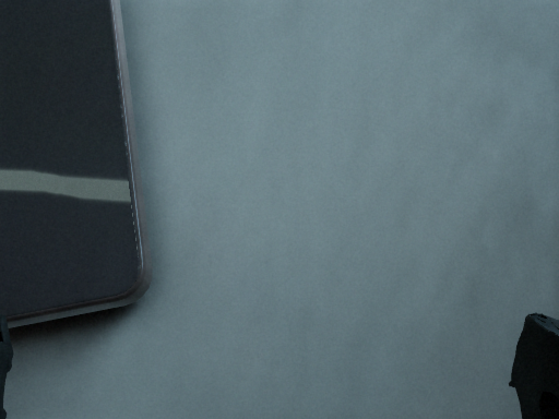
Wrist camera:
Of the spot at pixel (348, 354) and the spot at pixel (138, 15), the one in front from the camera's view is the spot at pixel (348, 354).
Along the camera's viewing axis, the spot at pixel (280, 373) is 6 inches out.
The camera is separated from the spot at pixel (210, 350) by 6 inches.
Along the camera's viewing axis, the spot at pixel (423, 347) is 6 inches out.
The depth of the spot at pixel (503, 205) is 7 inches.
